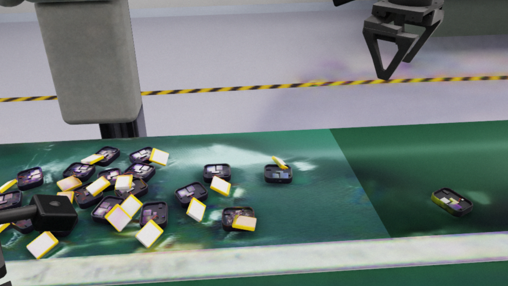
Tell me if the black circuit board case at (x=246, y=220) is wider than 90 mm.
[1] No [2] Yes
1
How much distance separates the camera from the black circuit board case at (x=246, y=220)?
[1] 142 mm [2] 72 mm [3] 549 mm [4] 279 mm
3
